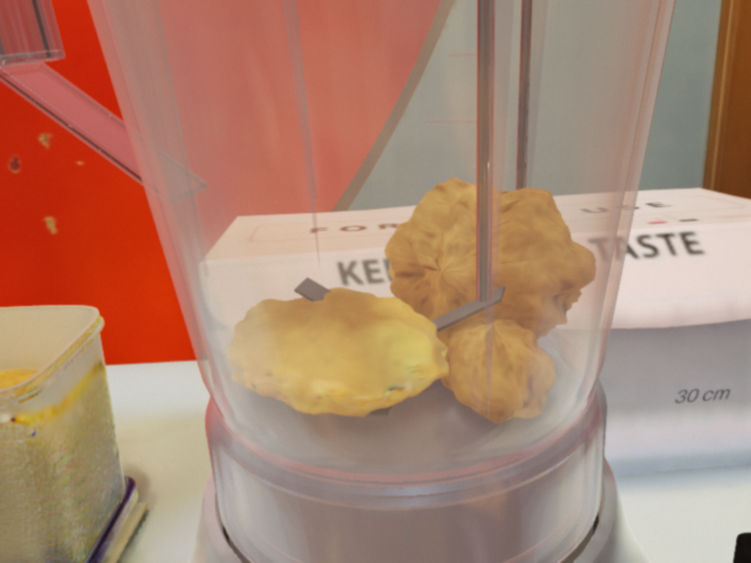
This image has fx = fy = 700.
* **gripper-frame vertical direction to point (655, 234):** down
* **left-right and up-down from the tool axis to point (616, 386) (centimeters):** right: 13.7 and down: 12.4
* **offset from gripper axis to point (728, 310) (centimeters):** right: 18.1 and down: 6.5
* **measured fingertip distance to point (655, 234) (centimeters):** 31.1
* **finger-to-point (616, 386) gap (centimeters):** 33.3
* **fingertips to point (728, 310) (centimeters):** 31.8
